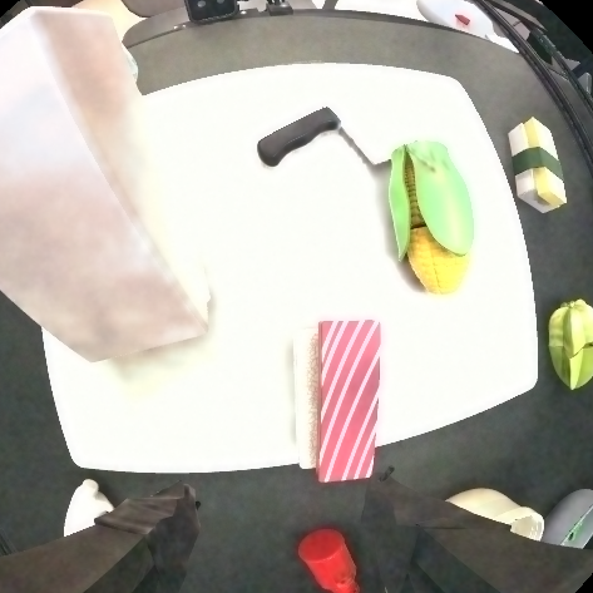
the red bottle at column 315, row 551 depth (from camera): 12.2 centimeters
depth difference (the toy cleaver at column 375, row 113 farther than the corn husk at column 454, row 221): 4.2 centimeters
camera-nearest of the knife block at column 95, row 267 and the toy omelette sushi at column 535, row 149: the knife block
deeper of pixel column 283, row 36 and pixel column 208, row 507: pixel column 283, row 36
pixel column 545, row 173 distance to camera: 13.8 centimeters
